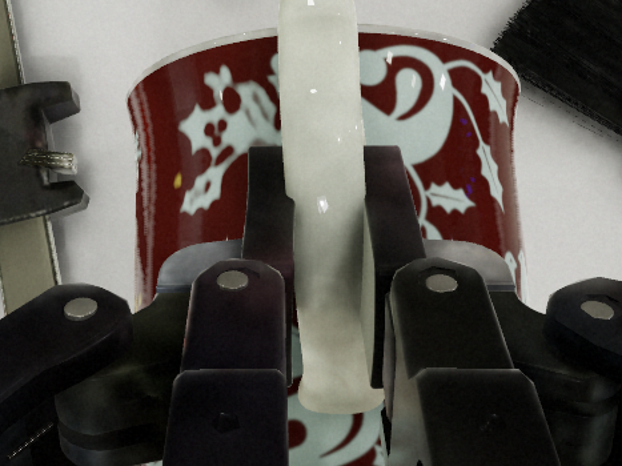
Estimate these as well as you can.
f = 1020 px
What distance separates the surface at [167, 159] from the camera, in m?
0.207 metres.
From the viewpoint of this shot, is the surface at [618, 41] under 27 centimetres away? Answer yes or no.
No.
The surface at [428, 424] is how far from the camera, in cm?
10.2 centimetres.
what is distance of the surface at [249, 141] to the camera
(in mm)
195 millimetres.
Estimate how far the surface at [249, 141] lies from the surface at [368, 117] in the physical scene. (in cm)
2.3 centimetres.
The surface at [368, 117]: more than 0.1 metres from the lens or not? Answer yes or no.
Yes.
